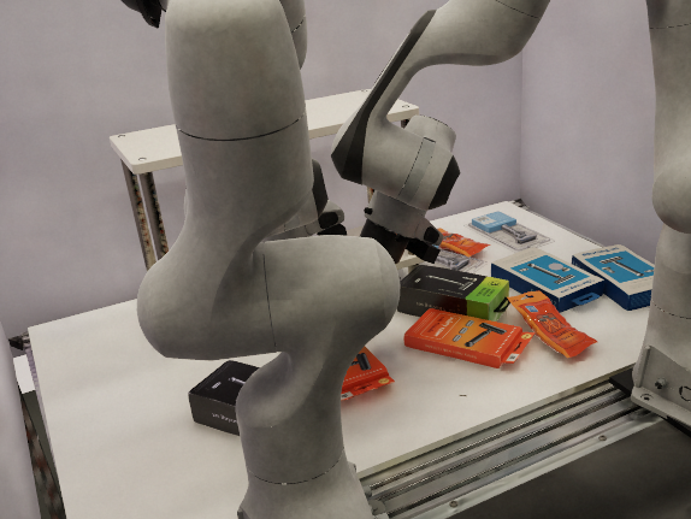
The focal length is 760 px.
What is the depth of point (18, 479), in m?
0.94
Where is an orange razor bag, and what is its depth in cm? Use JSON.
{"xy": [543, 328], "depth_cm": 128.0}
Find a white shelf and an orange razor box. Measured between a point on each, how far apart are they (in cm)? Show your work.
White shelf: at (146, 154), depth ~ 118.3 cm
Orange razor box: at (497, 340), depth ~ 124.8 cm
Gap in the image plane ~ 63.2 cm
Depth gap = 124.8 - 118.3 = 6.5 cm
Straight-line distance = sqrt(gap in the image plane**2 + depth gap**2) = sqrt(63.2**2 + 6.5**2) = 63.5 cm
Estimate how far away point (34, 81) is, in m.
1.30
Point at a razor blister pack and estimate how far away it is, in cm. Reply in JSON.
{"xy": [497, 222], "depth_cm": 170.2}
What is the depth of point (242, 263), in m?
0.67
